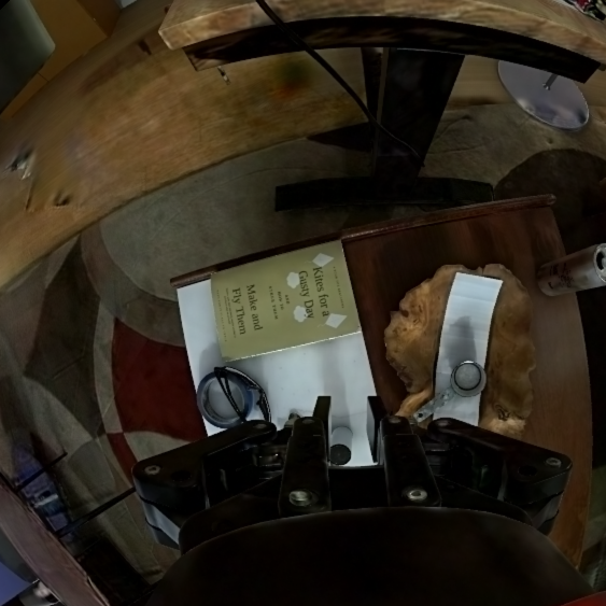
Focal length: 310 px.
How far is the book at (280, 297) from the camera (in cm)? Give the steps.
True size ≈ 13.8 cm
Endpoints: (271, 256), (292, 347)
Apparent size = √((292 - 271)² + (347 - 256)²) = 93 px
Depth = focal length · true size / apparent size = 310 · 13.8 / 93 = 46.0 cm
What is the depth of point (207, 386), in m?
0.465
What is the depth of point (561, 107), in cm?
86.4
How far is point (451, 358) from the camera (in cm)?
44.6
